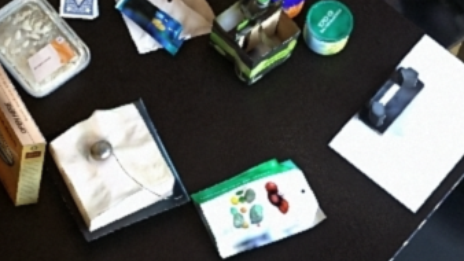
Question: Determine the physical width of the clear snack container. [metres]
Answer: 0.19

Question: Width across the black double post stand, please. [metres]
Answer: 0.06

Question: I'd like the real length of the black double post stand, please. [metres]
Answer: 0.14

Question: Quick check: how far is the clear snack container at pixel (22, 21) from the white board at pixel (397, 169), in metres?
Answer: 0.74

